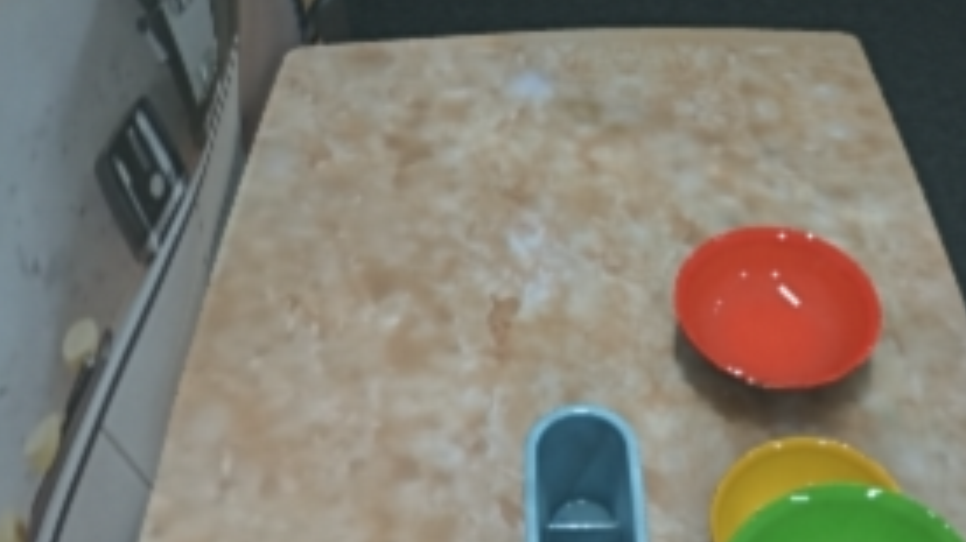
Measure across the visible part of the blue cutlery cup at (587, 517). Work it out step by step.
Actual size ≈ 7.6 cm
Endpoints: (525, 517), (646, 517)
Apparent size = 646 - 525 = 121 px
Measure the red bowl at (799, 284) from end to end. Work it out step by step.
Actual size ≈ 17.2 cm
Endpoints: (675, 307), (882, 307)
Apparent size = 882 - 675 = 207 px
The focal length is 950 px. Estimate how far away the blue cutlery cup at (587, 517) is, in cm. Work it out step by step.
Distance from the camera = focal length · actual size / apparent size = 950 · 7.6 / 121 = 59.7 cm
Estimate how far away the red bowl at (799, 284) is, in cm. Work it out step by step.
Distance from the camera = focal length · actual size / apparent size = 950 · 17.2 / 207 = 78.9 cm
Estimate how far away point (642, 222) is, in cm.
89.8
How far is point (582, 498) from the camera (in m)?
0.703
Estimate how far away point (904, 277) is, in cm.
84.6
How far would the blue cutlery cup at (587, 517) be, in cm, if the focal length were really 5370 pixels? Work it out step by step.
Distance from the camera = focal length · actual size / apparent size = 5370 · 7.6 / 121 = 337.3 cm
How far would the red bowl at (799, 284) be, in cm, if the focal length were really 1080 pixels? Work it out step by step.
Distance from the camera = focal length · actual size / apparent size = 1080 · 17.2 / 207 = 89.7 cm
